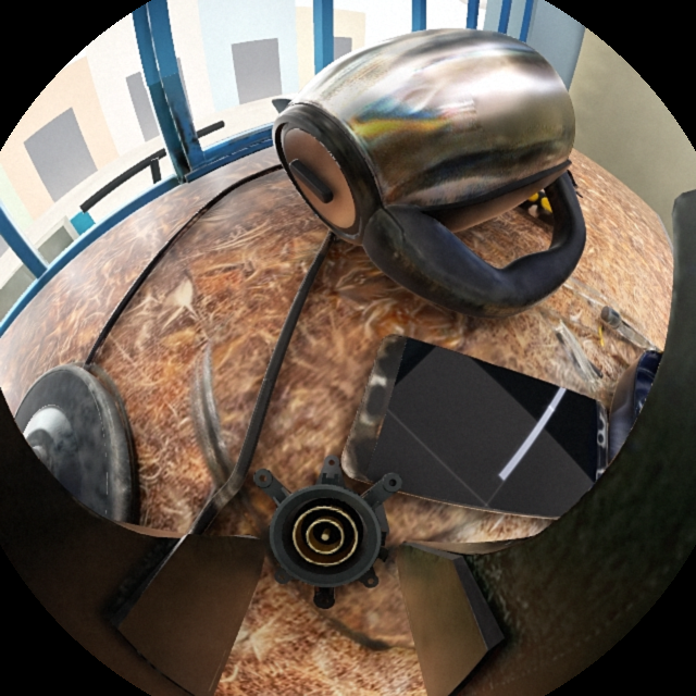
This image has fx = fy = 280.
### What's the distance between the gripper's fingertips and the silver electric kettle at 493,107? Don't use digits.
Twenty centimetres.

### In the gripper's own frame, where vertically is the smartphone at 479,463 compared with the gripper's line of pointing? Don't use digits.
Two centimetres up.

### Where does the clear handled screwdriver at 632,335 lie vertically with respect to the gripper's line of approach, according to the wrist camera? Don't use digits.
Seven centimetres up.

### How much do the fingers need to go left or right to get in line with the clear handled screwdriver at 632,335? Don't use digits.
Twenty-four centimetres right.

